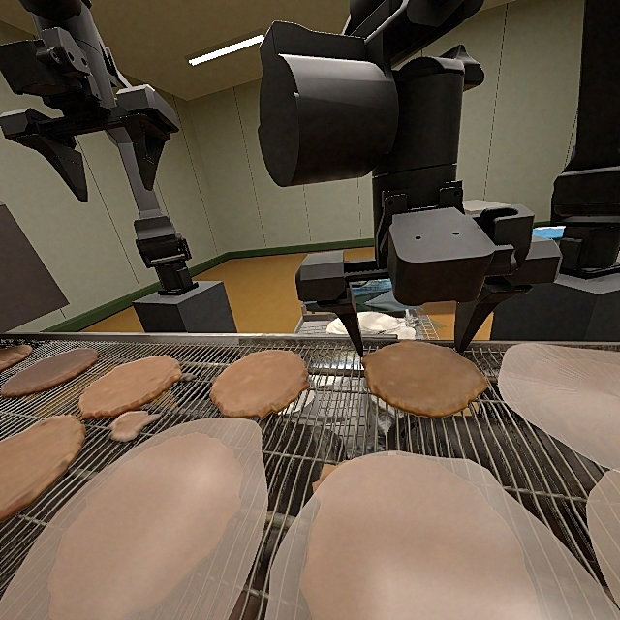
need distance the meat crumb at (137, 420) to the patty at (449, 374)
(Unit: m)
0.260 m

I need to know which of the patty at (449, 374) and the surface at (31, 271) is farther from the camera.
the surface at (31, 271)

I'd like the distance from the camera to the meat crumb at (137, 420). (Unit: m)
0.215 m

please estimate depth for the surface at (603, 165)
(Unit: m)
0.301 m

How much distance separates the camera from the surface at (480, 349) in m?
0.247 m

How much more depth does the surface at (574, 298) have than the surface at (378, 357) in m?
0.098 m

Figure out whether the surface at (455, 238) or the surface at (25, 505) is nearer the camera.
the surface at (455, 238)

